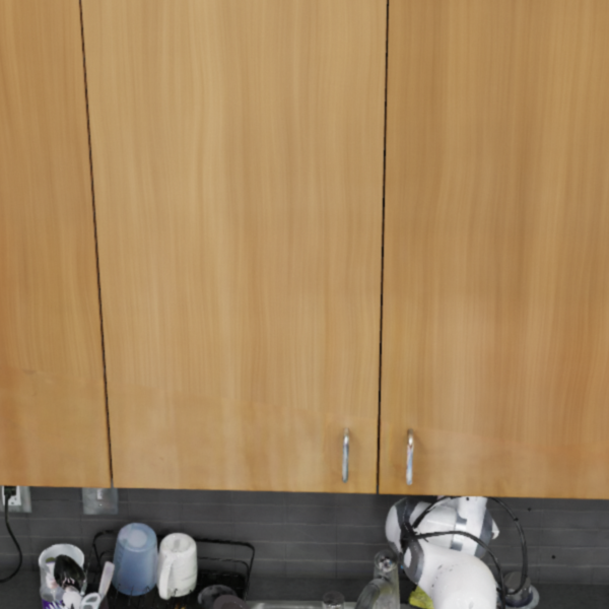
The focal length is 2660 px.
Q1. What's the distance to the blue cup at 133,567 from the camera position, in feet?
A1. 16.3 feet.

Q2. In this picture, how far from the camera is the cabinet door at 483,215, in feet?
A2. 13.7 feet.

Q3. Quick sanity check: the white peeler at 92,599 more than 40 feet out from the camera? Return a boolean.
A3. False

